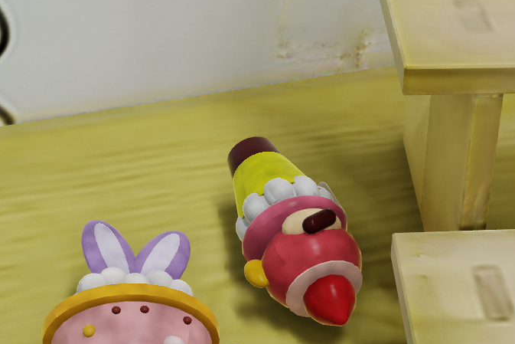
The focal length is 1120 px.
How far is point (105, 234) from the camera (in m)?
0.381
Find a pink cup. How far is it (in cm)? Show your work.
Position in the image: (103, 333)
Edges: (43, 322), (217, 322)
Apparent size = 217 - 43 = 174 px
Real size ≈ 5.2 cm
Depth = focal length × real size / apparent size = 1120 × 5.2 / 174 = 33.5 cm
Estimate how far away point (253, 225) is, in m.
0.388
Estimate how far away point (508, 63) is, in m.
0.329
